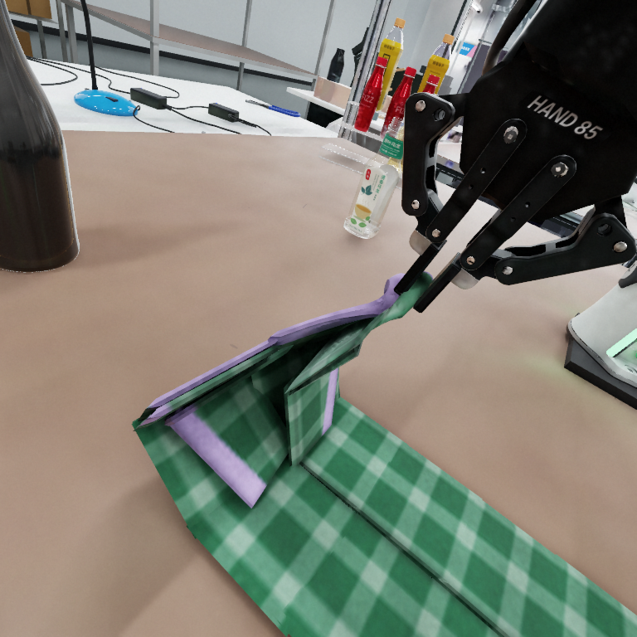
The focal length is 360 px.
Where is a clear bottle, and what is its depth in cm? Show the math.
Position in the image: (381, 192)
Edges: (362, 171), (397, 184)
Span in pixels = √((397 - 362)² + (184 - 171)²) = 37 px
Actual span ≈ 6.8 cm
Depth = focal length · actual span / span in pixels = 360 · 6.8 / 37 = 66.2 cm
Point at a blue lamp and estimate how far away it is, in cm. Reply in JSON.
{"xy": [89, 98], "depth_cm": 87.6}
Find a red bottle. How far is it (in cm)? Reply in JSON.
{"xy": [369, 92], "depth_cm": 103.9}
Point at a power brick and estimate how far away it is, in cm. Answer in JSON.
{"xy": [151, 100], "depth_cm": 103.9}
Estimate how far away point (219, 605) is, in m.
0.205
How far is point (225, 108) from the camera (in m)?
1.173
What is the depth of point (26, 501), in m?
0.218
